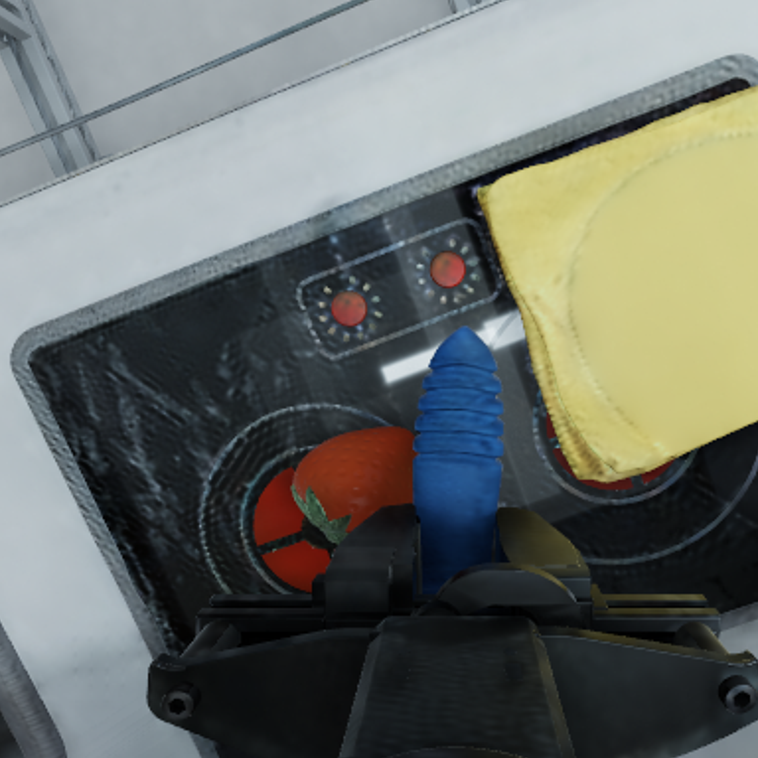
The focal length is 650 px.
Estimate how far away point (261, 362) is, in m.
0.227
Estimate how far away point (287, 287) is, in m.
0.223
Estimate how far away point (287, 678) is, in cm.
10.5
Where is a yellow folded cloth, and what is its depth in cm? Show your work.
Location: (638, 273)
Endpoints: (623, 136), (732, 432)
Size in the image = √((732 - 623)² + (432 - 136)²) = 315 px
Real size ≈ 10.6 cm
Depth = focal length × real size / size in the image = 650 × 10.6 / 315 = 21.9 cm
